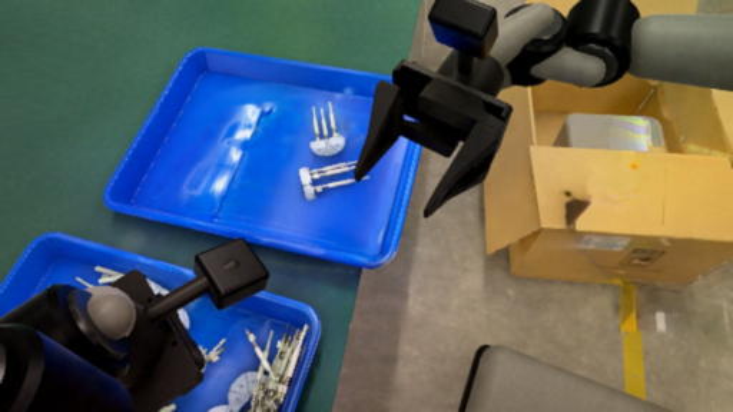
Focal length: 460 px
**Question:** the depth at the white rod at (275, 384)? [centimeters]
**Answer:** about 40.2 centimeters

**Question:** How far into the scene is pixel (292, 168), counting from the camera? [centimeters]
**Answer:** about 53.8 centimeters

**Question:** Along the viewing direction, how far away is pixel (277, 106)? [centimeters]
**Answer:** about 58.3 centimeters

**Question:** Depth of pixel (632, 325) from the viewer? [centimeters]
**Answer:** about 110.8 centimeters

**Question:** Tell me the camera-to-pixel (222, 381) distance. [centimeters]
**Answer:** about 43.2 centimeters

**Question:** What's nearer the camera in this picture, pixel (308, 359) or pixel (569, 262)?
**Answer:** pixel (308, 359)

